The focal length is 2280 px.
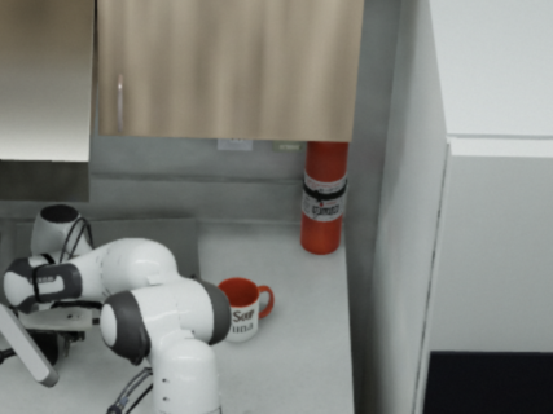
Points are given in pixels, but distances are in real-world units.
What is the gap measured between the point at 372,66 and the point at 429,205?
68.8 centimetres

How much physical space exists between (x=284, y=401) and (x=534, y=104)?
921mm

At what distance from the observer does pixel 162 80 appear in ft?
12.876

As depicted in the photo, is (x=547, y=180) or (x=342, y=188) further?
(x=342, y=188)

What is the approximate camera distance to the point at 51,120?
3.738 m

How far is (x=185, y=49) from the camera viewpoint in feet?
12.729

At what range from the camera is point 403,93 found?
414.7 centimetres

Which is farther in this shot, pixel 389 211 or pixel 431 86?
pixel 389 211

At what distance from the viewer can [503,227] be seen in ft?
11.758

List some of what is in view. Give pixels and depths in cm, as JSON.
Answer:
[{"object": "red canister", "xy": [324, 201], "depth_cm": 443.7}]

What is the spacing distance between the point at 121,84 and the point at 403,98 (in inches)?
21.90

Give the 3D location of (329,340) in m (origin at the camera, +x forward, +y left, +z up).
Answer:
(4.358, -0.102, -0.256)

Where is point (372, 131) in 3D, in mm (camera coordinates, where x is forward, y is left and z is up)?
(4467, -188, 149)

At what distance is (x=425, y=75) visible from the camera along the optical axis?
3814mm

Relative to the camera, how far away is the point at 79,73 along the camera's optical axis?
3765mm

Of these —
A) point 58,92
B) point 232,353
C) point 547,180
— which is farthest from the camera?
point 232,353

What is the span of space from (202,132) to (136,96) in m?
0.140

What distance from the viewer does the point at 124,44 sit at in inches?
152.39
